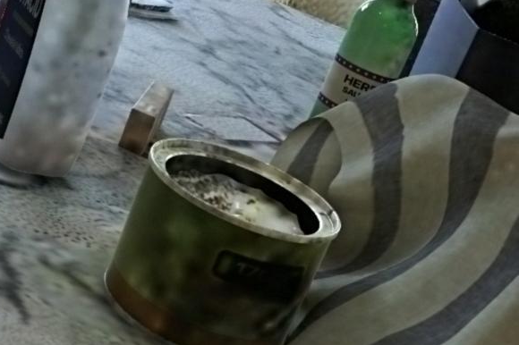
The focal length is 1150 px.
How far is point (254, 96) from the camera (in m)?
0.892
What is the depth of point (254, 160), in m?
0.513
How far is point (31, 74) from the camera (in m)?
0.544
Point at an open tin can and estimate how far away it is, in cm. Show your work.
Position in the image: (199, 206)
Edges: (129, 212), (304, 297)
Apparent size = √((304 - 129)² + (297 - 212)²) = 195 px
Actual size ≈ 8.0 cm
Depth = focal length × actual size / apparent size = 1150 × 8.0 / 195 = 47.2 cm
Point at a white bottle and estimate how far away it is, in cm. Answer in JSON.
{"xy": [31, 71], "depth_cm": 54.3}
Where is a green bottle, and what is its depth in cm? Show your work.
Position in the image: (378, 64)
Edges: (351, 19), (412, 46)
Apparent size = √((412 - 351)² + (46 - 19)²) = 67 px
Actual size ≈ 4.7 cm
Depth = focal length × actual size / apparent size = 1150 × 4.7 / 67 = 80.7 cm
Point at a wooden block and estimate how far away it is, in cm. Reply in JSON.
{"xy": [142, 126], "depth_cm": 65.4}
